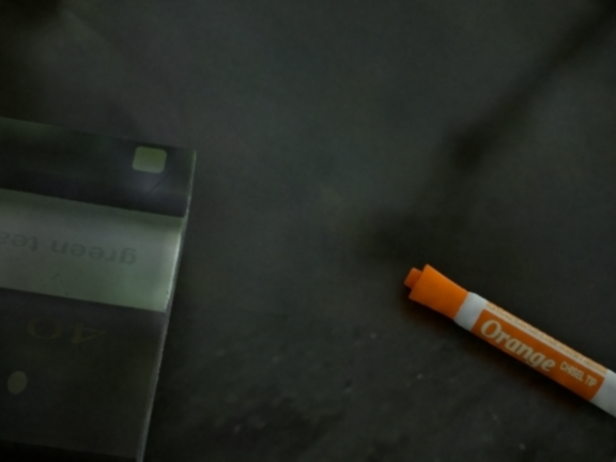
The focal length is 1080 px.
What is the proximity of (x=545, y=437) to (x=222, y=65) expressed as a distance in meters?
0.250

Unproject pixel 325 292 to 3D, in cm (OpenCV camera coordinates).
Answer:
(0.8, 2.9, 51.4)

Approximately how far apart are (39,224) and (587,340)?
26.7 centimetres

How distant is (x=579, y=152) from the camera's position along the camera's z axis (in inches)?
22.57

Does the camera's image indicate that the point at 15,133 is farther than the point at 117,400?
Yes

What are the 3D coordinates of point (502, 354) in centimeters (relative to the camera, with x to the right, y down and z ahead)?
(9.2, 5.9, 51.1)

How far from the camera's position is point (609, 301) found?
1.748 ft

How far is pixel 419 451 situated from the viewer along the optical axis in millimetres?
483

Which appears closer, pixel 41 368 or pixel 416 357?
pixel 41 368

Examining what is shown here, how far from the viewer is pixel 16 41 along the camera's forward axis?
557 millimetres

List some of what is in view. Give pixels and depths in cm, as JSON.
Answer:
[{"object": "orange marker", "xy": [513, 332], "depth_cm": 49.8}]

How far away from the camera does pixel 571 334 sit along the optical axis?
52.1 centimetres

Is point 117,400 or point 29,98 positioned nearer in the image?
point 117,400

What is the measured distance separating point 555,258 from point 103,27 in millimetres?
263

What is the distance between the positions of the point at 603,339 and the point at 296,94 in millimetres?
200

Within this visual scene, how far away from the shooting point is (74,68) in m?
0.554

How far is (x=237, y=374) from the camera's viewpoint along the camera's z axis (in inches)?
19.23

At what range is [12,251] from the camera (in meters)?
0.406
